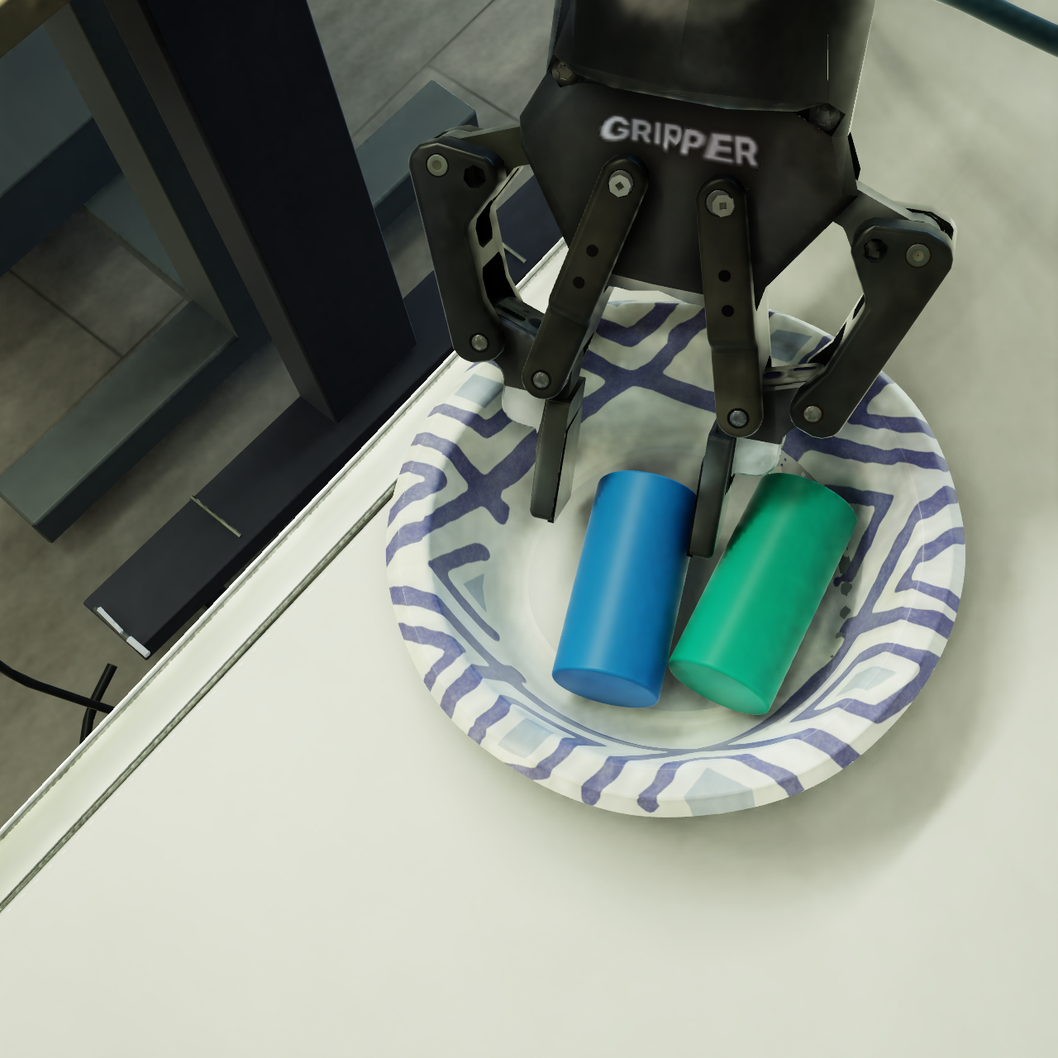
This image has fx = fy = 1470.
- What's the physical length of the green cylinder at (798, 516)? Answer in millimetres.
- Approx. 67 mm
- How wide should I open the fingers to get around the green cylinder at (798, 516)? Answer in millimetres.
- Approx. 30 mm
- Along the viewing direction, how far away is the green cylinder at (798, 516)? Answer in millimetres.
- Approx. 402 mm
